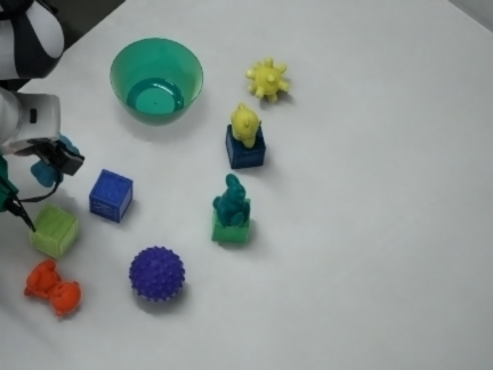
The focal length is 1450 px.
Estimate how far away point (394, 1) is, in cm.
259.3
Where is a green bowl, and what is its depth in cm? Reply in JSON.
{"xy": [151, 73], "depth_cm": 245.2}
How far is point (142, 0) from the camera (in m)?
2.547
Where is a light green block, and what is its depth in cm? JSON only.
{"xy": [59, 233], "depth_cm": 224.4}
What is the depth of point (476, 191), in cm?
241.0
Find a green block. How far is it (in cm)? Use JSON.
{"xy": [219, 235], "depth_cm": 230.4}
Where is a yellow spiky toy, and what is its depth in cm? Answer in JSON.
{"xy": [267, 80], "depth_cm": 241.2}
